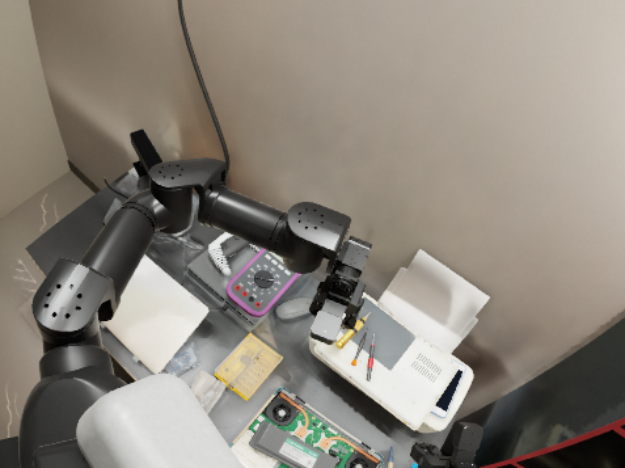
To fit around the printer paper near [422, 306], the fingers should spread 210 millimetres.
